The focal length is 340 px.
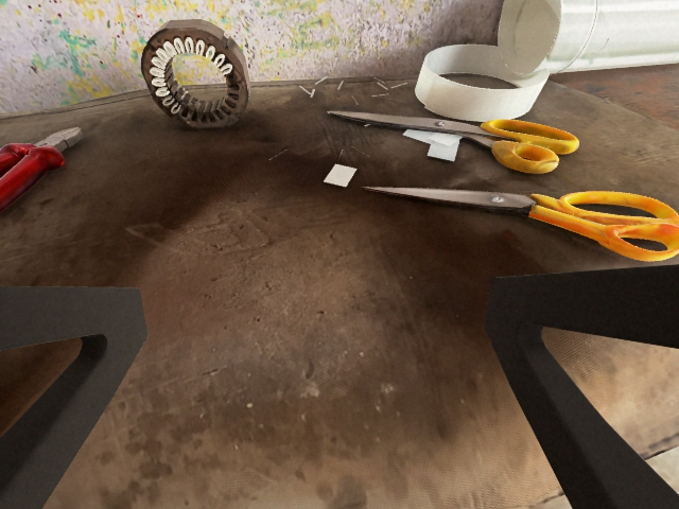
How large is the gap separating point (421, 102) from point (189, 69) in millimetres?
303

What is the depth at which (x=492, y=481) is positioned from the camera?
0.231 m

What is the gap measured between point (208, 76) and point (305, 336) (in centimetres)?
40.6

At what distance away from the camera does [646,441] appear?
0.233 meters

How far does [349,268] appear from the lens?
246mm

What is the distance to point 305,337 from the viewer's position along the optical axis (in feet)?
0.691

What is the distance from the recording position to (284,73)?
46.8 centimetres

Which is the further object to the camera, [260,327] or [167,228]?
[167,228]

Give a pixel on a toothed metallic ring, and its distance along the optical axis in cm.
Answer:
[159, 89], 33.9 cm

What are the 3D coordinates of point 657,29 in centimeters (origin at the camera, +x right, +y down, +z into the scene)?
(38.3, -27.2, 40.8)

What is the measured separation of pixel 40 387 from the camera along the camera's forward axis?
7.51 inches

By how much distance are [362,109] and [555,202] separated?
24.1 centimetres

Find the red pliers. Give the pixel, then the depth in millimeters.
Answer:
(40, 155), 314 millimeters

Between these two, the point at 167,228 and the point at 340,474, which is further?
the point at 167,228

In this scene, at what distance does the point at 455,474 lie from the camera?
0.226 m

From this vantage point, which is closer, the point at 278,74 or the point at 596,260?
the point at 596,260

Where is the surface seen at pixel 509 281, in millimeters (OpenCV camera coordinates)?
(38, 6, 75)

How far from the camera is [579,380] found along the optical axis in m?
0.229

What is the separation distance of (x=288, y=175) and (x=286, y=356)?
182 mm

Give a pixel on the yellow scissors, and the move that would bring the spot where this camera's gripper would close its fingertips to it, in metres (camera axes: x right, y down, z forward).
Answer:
(601, 226), offset (0.203, -0.035, 0.167)
